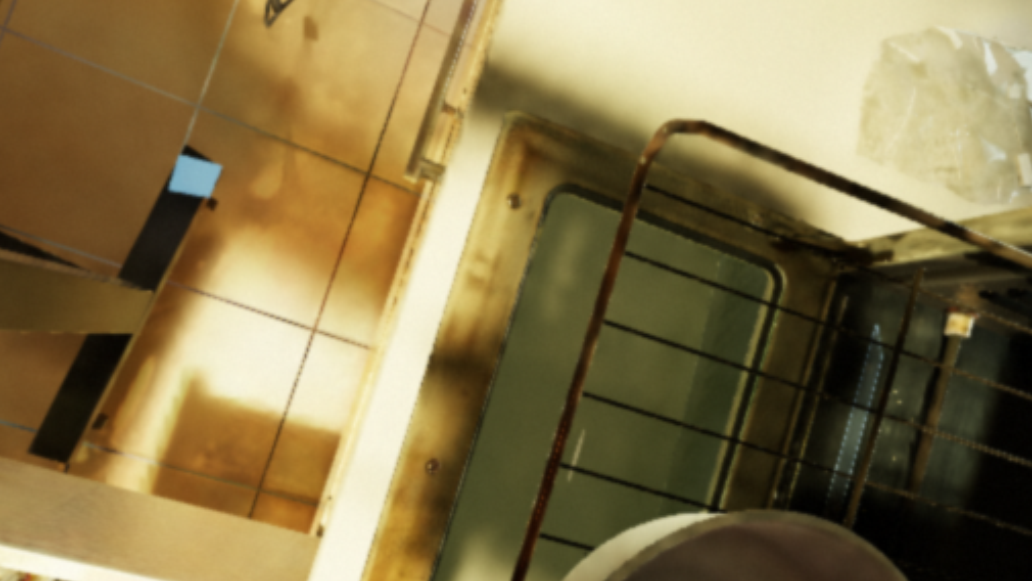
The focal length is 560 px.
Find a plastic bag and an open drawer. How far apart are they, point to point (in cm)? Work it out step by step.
Plastic bag: pixel (953, 113), depth ≈ 39.7 cm
Open drawer: pixel (272, 569), depth ≈ 43.1 cm
Gap in the image plane ≈ 59.9 cm
Depth gap = 43.1 - 39.7 = 3.4 cm
Straight-line distance = √(gap in the image plane² + depth gap²) = √(59.9² + 3.4²) = 60.0 cm
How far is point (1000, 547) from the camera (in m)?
0.335
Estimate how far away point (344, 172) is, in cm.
120.6
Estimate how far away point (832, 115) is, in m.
0.381
